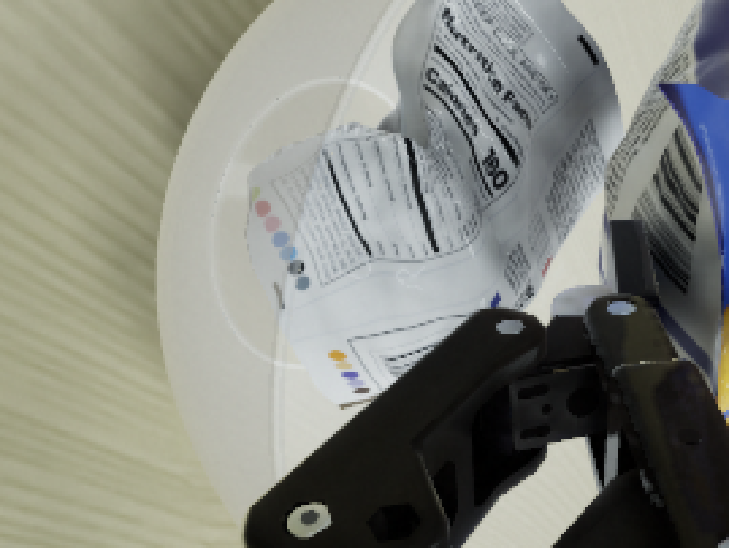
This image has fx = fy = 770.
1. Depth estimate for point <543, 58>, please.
Around 206 millimetres.
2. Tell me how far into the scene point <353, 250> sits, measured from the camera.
Around 206 millimetres.
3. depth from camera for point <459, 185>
Around 197 millimetres.
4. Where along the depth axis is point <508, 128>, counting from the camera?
Around 198 millimetres.
